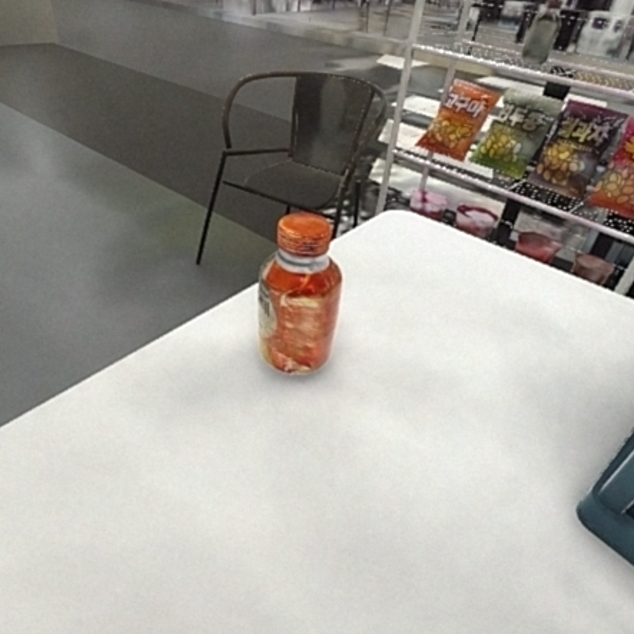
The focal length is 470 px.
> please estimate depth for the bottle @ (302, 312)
Maybe 34.6 cm.
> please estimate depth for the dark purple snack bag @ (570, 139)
Maybe 117.5 cm.
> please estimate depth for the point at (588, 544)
Maybe 30.9 cm.
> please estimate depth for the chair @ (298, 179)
Maybe 179.6 cm.
